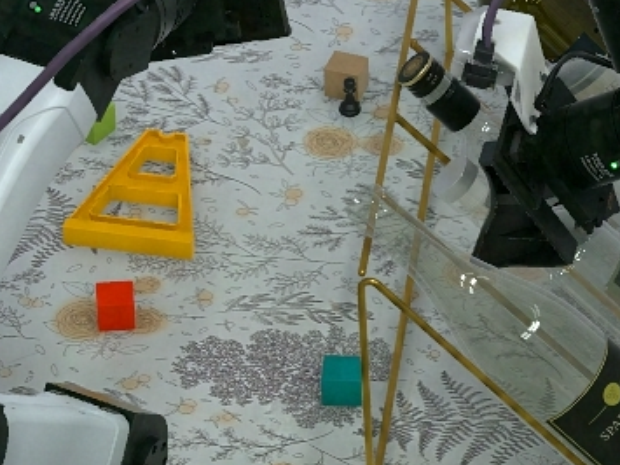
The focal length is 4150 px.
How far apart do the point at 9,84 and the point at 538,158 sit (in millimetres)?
430

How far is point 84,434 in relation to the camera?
257.0cm

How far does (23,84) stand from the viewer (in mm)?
2401

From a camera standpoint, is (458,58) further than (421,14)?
No

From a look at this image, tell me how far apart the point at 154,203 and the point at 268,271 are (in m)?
0.113

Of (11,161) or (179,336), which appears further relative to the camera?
(179,336)

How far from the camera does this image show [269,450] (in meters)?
2.850

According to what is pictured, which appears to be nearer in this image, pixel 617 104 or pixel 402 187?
pixel 617 104

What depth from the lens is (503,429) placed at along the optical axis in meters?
2.863

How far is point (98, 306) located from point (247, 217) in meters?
0.165

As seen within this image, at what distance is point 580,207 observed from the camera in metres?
2.707

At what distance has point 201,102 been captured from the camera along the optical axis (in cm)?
315.2

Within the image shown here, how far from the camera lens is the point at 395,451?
2847 millimetres

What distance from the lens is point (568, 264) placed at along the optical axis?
8.937 ft

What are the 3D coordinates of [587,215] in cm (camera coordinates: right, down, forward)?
(18.2, -1.1, 271.2)

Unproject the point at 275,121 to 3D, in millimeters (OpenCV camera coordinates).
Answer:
(-26, -84, 3132)

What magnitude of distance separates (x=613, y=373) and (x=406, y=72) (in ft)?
0.845
